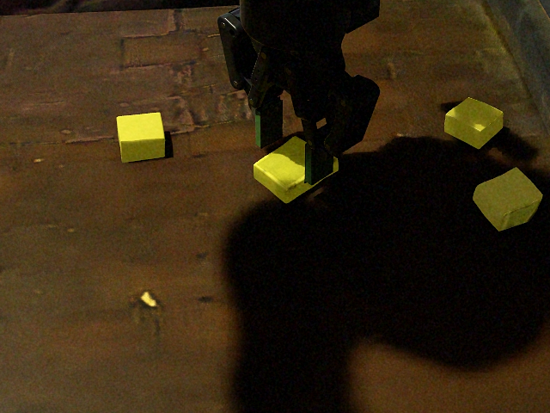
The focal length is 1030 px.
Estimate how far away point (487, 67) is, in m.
0.90
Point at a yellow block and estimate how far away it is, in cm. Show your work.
Position in the image: (467, 120)
Endpoints: (450, 110), (496, 133)
Size in the image = sqrt((496 - 450)**2 + (133 - 110)**2) = 51 px
Real size ~ 4.2 cm
Depth = focal length * real size / size in the image = 1030 * 4.2 / 51 = 84.8 cm
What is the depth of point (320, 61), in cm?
68.2
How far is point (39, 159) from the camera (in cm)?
81.3
